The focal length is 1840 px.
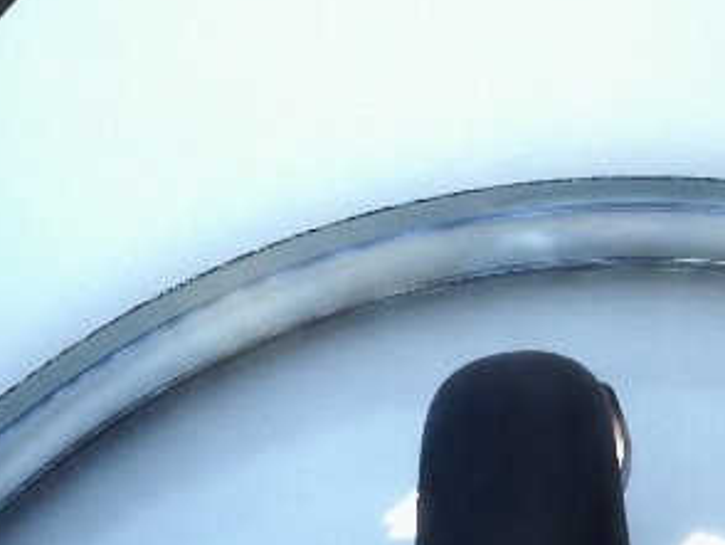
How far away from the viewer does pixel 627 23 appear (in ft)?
0.71

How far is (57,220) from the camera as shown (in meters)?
0.21

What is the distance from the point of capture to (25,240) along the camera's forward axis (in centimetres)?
21.3

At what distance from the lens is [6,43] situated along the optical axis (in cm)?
23.2

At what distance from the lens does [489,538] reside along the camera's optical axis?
0.327ft

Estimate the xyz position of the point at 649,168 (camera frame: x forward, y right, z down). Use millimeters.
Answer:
(204, 32, -12)

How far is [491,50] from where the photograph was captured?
21.9 cm

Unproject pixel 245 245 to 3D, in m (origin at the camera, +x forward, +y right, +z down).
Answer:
(0.207, -0.013, -0.003)

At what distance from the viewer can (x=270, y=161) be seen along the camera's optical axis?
0.21 m

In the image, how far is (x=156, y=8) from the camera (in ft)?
0.76

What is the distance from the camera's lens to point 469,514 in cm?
10.2
